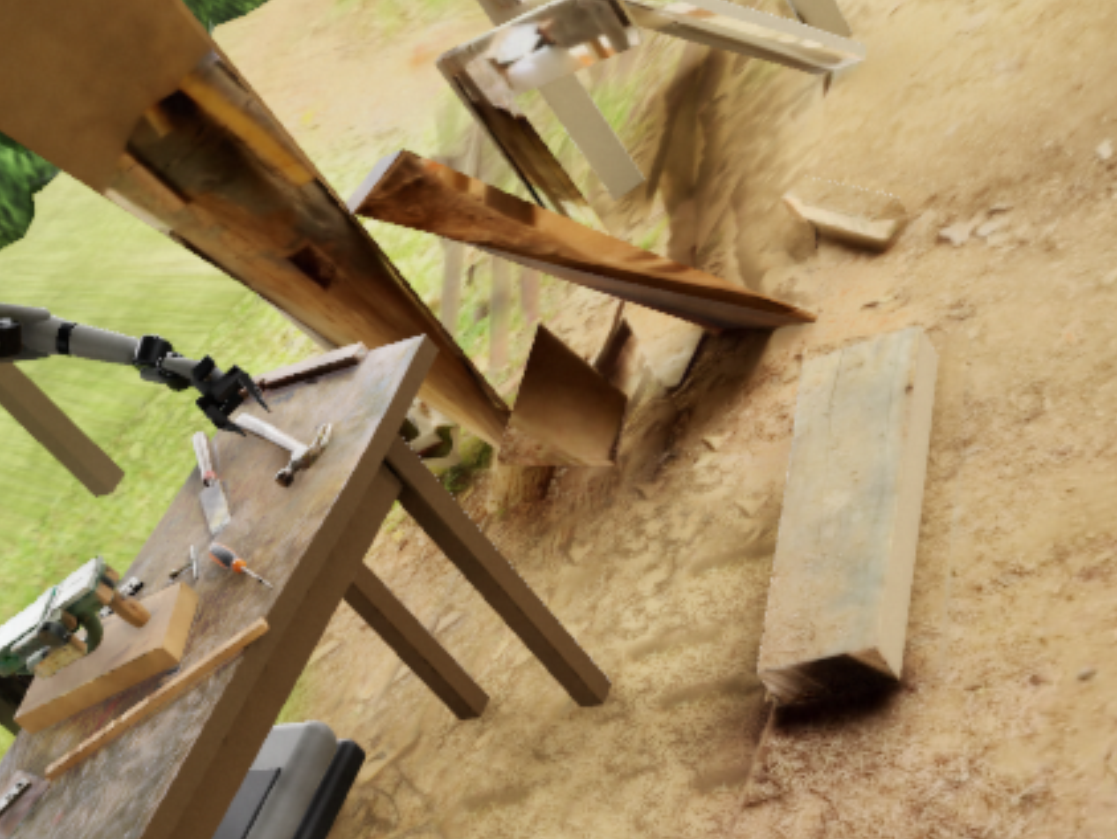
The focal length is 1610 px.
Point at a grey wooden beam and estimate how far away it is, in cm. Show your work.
Position in the image: (877, 390)
Endpoints: (783, 506), (917, 523)
Size in pixels = √((917 − 783)² + (523 − 506)²) = 135 px
Real size ≈ 26.5 cm
Distance = focal length × real size / size in pixels = 1610 × 26.5 / 135 = 316.0 cm
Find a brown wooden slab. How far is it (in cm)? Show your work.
Position in the image: (559, 242)
Endpoints: (365, 177), (814, 322)
Size in pixels = √((814 − 365)² + (322 − 177)²) = 472 px
Real size ≈ 105.4 cm
Distance = focal length × real size / size in pixels = 1610 × 105.4 / 472 = 359.5 cm
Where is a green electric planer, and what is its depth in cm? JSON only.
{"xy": [27, 633], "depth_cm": 251.8}
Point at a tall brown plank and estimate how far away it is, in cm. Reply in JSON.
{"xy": [197, 162], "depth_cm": 308.2}
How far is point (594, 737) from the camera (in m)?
3.089
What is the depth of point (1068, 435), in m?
2.927
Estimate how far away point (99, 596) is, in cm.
246.1
